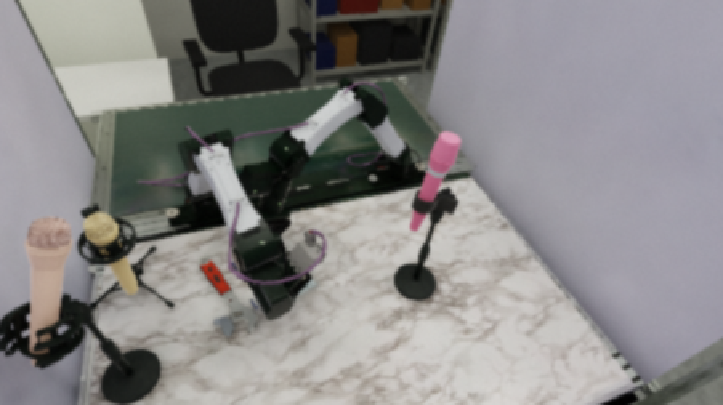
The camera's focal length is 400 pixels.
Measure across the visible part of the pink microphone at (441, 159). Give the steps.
Actual size ≈ 14.6 cm
Edges: (424, 200), (453, 133)
Apparent size = √((453 − 424)² + (200 − 133)²) = 73 px
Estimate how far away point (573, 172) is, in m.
1.013
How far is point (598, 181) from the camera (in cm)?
95.1
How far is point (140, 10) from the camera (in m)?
1.865
